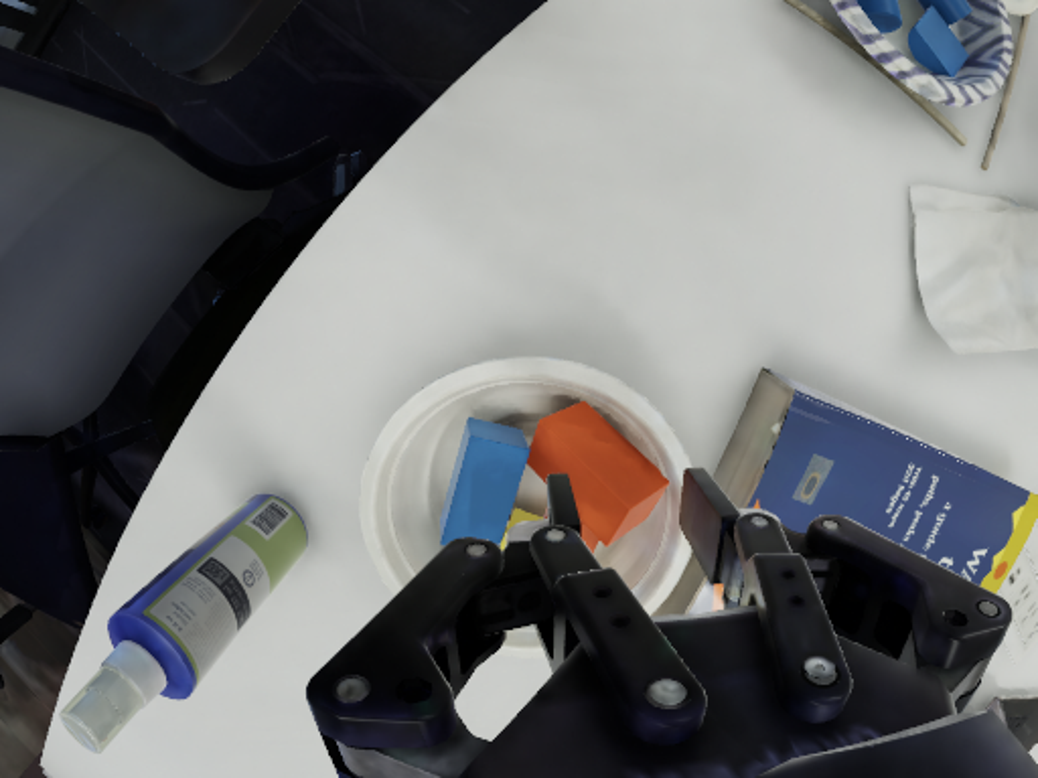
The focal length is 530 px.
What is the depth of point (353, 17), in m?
0.880
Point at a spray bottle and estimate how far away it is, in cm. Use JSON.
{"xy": [199, 631], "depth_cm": 18.7}
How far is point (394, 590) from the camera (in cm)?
24.1
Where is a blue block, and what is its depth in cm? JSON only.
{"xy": [499, 464], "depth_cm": 24.6}
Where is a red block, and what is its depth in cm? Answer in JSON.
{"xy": [588, 452], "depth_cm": 23.0}
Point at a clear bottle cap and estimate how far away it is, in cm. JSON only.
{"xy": [104, 720], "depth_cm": 12.9}
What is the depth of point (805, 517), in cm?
23.7
